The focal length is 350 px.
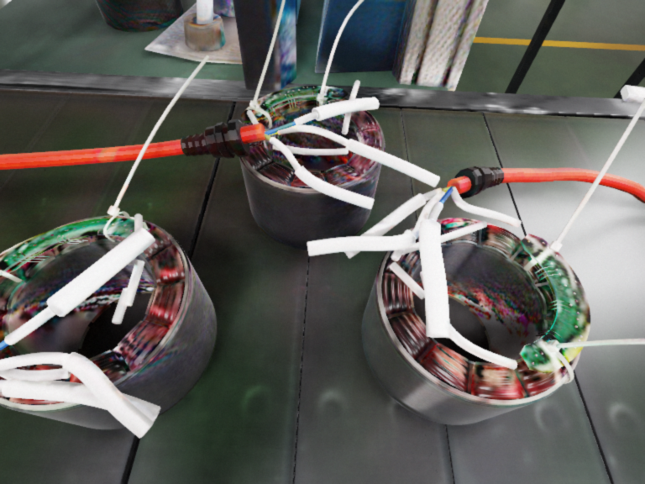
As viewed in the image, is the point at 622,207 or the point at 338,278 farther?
the point at 622,207

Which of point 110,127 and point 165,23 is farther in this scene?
point 165,23

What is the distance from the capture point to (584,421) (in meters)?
0.24

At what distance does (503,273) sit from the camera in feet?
0.76

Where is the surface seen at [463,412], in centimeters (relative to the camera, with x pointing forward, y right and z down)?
(19.3, 7.7, 9.3)

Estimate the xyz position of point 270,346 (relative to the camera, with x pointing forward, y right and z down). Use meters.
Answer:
(0.263, -0.039, 0.078)

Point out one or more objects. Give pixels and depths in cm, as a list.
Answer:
- stator [305, 118]: 22.8 cm
- short brownish cylinder [192, 39]: 46.9 cm
- cable [482, 175]: 21.9 cm

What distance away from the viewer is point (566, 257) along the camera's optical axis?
31.5cm

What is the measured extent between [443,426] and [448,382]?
84 mm

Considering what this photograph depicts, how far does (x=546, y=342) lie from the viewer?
0.590ft

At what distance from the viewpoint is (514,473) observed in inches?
8.77

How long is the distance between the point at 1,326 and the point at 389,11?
47.0cm

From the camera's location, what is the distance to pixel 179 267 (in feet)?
0.68

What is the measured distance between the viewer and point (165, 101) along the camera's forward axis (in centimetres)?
42.5

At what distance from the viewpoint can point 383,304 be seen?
7.86 inches

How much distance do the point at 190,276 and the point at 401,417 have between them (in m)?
0.17

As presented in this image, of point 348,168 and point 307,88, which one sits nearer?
point 348,168

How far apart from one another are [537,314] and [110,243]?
0.26m
